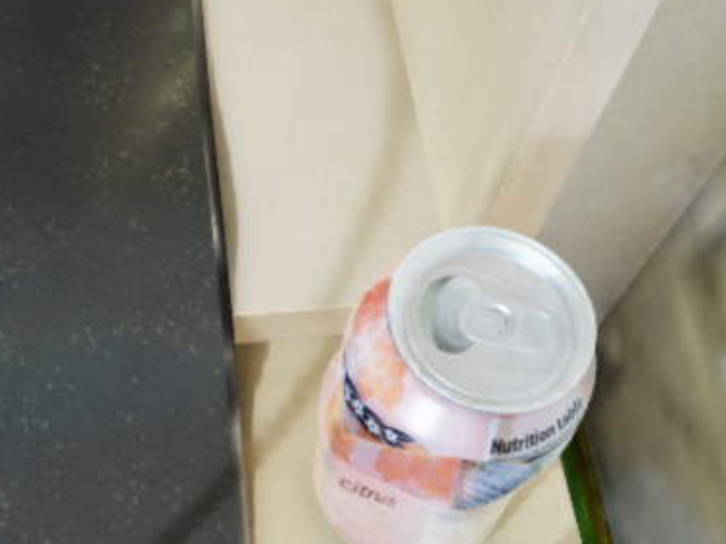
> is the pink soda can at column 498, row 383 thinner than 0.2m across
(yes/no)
Yes
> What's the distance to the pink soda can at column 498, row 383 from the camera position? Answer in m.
0.267
